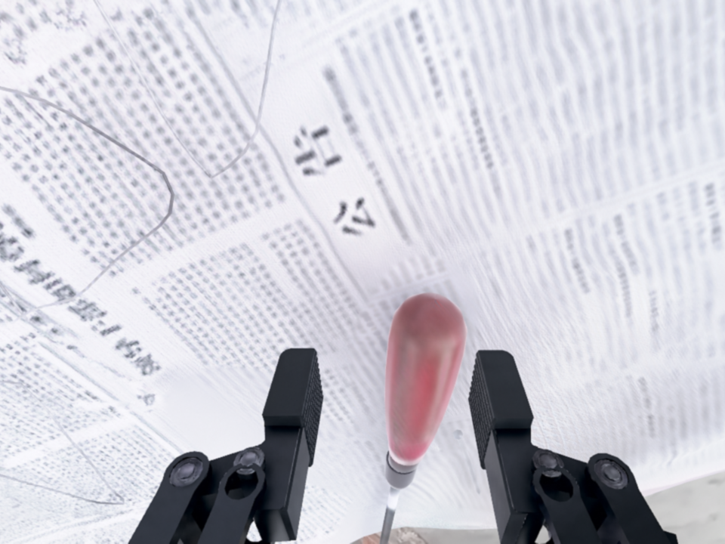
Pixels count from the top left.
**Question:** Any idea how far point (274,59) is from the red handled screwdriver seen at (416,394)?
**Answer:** 0.100 m

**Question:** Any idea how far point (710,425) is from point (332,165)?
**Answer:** 0.161 m

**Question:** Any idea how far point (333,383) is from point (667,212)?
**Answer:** 0.126 m

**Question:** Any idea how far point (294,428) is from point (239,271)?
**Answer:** 0.068 m

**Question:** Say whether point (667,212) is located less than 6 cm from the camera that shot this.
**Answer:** No

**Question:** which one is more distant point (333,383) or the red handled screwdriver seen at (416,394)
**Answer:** Point (333,383)

